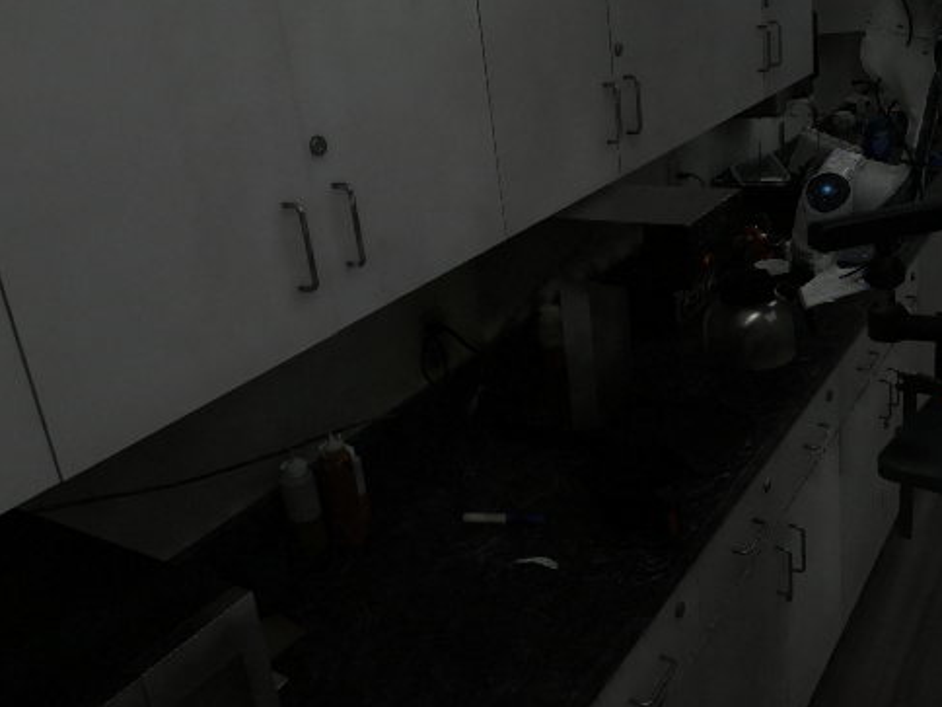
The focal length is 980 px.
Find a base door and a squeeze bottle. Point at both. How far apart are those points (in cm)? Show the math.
Base door: pixel (863, 464), depth ≈ 240.7 cm
Squeeze bottle: pixel (306, 491), depth ≈ 155.2 cm
Difference in the image plane ≈ 123.0 cm
Depth difference = 240.7 - 155.2 = 85.5 cm
Straight-line distance = √(difference in the image plane² + depth difference²) = √(123.0² + 85.5²) = 149.8 cm
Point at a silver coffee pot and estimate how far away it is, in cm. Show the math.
Pixel: (756, 322)
Edge pixels: (704, 325), (791, 320)
Apparent span = √((791 - 704)² + (325 - 320)²) = 87 px
True span ≈ 15.8 cm
Distance from the camera = focal length · true span / apparent span = 980 · 15.8 / 87 = 178.0 cm
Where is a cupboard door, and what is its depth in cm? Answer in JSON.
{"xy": [534, 104], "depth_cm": 155.9}
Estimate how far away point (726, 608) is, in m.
1.676
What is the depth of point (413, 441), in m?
1.885
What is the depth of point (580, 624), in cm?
134.5
